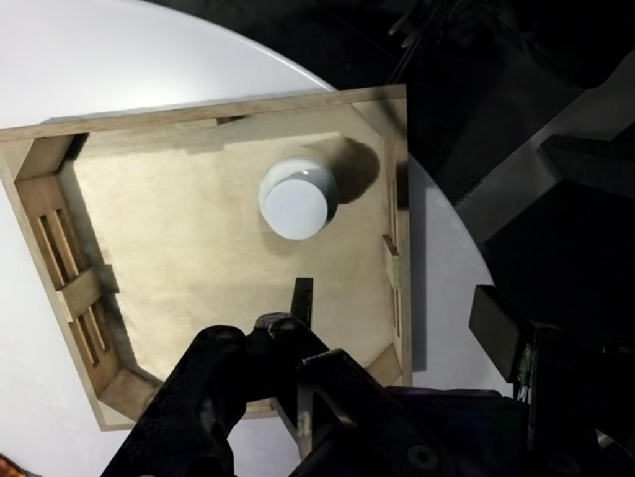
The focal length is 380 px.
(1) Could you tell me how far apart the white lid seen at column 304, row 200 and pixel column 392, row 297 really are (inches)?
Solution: roughly 6.6 inches
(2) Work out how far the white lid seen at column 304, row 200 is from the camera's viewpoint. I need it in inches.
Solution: roughly 9.2 inches
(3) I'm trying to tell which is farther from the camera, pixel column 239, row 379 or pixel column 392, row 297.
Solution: pixel column 392, row 297
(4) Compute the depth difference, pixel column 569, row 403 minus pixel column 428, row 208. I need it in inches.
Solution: roughly -10.1 inches
